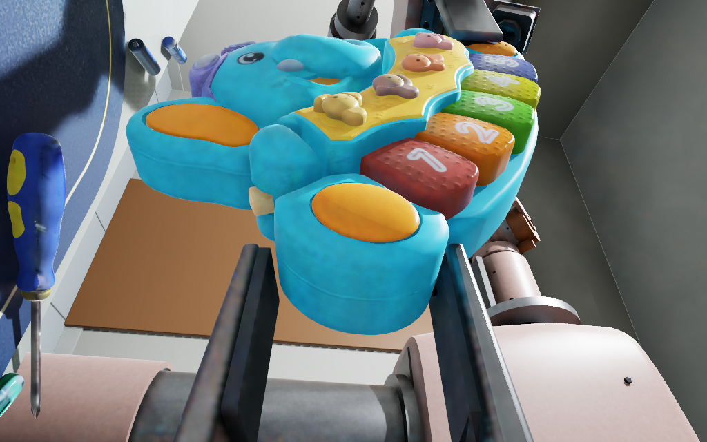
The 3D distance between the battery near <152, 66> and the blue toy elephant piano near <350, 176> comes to 406 millimeters.
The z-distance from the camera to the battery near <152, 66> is 437 millimeters.
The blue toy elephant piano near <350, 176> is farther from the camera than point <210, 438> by 37 millimeters.
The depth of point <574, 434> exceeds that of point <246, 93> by 295 millimeters.
